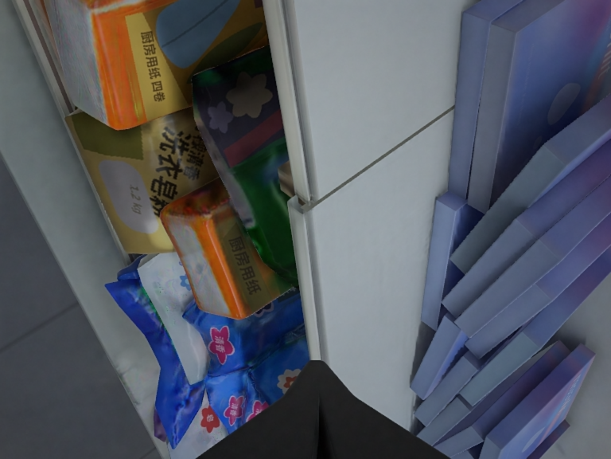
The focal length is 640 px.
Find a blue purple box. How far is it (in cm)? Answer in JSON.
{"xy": [587, 211], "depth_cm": 41.5}
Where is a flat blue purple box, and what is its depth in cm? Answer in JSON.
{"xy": [547, 403], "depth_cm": 64.1}
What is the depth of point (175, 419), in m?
1.096
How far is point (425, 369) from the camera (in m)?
0.597
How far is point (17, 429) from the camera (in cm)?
175.7
